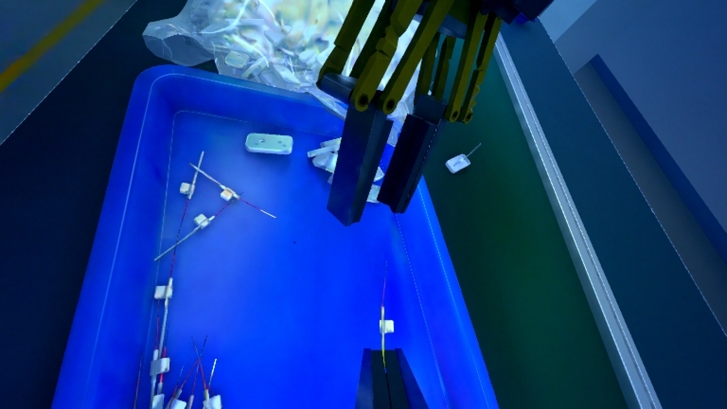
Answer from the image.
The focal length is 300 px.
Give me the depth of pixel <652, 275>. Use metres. Roughly 0.51 metres.
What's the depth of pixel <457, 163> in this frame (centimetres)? About 43 centimetres from the camera.
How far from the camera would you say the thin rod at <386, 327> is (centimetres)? I'd estimate 20 centimetres.
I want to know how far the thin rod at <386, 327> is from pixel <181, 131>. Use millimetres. 236 millimetres or so.
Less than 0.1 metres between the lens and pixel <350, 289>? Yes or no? no
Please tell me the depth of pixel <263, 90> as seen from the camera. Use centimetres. Looks like 29 centimetres.
